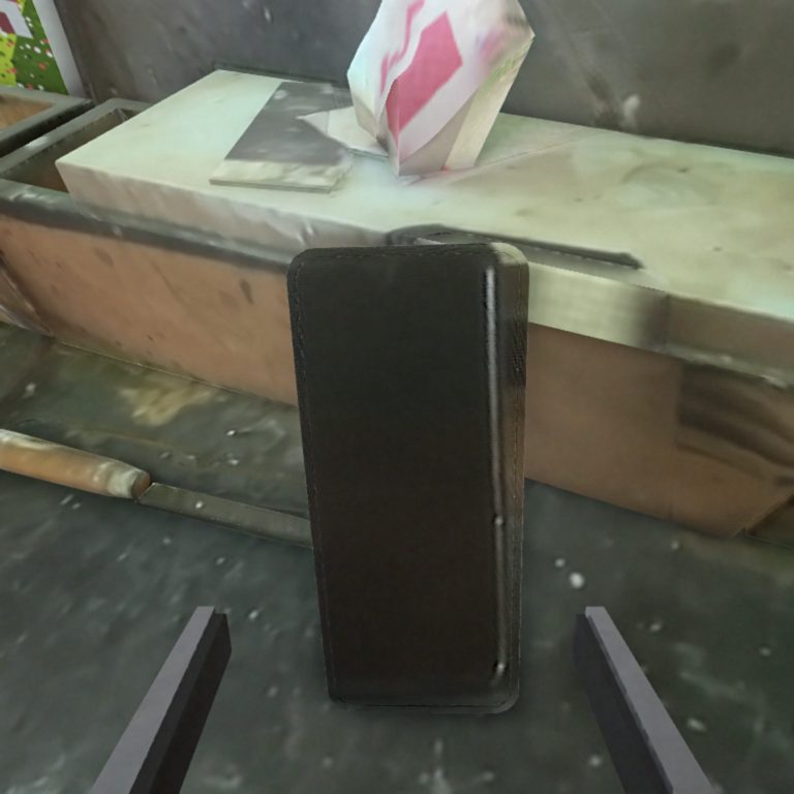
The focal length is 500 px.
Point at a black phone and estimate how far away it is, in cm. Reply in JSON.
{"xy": [380, 354], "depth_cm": 16.7}
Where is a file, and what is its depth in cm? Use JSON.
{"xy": [86, 476], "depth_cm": 23.7}
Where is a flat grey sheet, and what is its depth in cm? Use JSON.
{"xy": [281, 142], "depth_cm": 21.5}
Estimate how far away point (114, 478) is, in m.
0.237
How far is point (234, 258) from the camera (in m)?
0.213
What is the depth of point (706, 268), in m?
0.167
